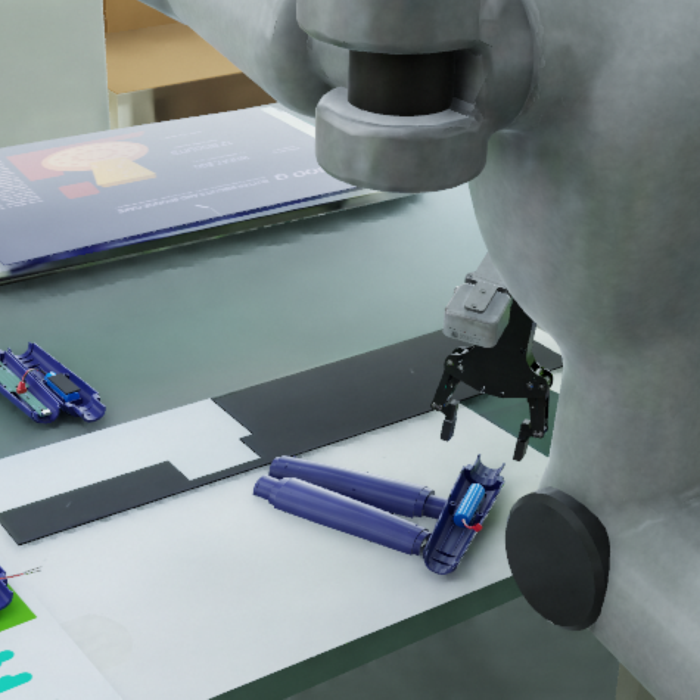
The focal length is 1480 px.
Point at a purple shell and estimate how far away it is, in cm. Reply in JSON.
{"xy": [316, 504], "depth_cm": 125.1}
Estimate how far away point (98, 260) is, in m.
1.714
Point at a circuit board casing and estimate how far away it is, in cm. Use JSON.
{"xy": [43, 407], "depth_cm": 140.9}
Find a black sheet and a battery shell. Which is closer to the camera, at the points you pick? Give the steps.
Black sheet: pixel (364, 380), depth ≈ 147.7 cm
Battery shell: pixel (464, 498), depth ≈ 125.9 cm
Depths: 125.9 < 147.7
Closer: battery shell
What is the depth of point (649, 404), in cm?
99.2
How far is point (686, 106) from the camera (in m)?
0.825
